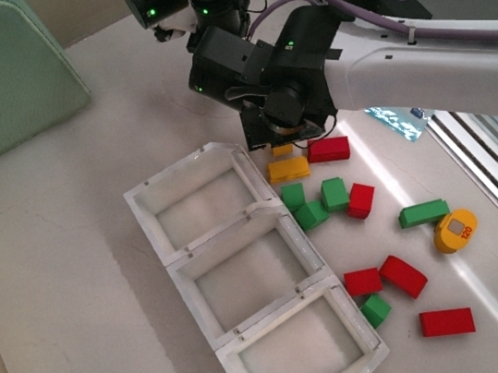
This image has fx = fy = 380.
The white container located at <239, 295> has a width of 121mm.
From the image, the width of the red toy brick located at <360, 287> is estimated at 33mm.
The estimate for the length of the red toy brick located at <360, 287> is 48mm.
